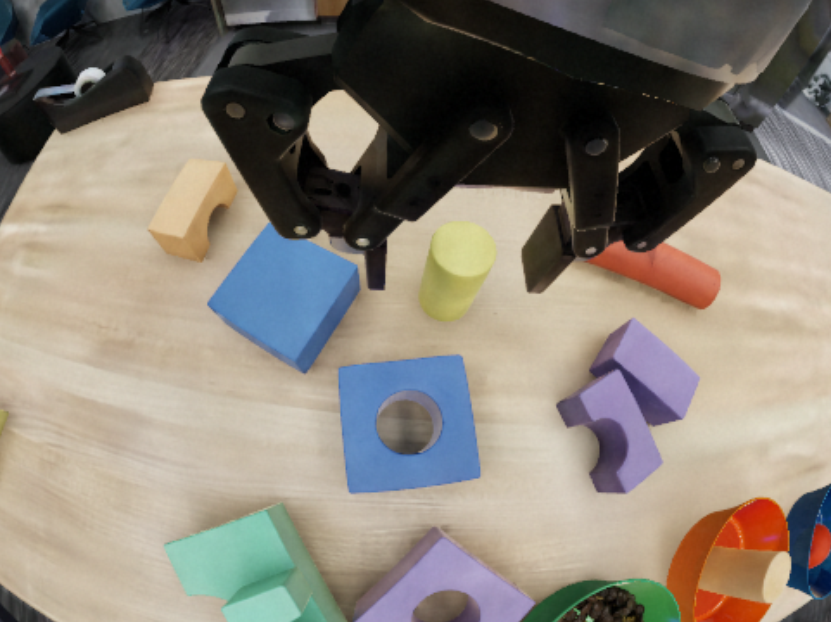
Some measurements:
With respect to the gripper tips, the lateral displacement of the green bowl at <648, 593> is 144 millimetres right.
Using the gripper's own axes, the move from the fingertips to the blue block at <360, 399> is 43 millimetres left, 43 millimetres down and 74 millimetres forward.
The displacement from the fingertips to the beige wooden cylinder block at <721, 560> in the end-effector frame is 223 millimetres right, 195 millimetres down and 80 millimetres forward.
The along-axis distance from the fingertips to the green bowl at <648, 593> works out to 75 millimetres.
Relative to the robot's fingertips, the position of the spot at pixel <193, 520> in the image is lower.
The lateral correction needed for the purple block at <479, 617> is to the right.
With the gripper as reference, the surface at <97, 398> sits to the left.
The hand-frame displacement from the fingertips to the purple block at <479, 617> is 24 millimetres right, 178 millimetres down and 74 millimetres forward.
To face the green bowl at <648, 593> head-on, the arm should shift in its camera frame down.
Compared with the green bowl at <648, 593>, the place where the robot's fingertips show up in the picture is higher.
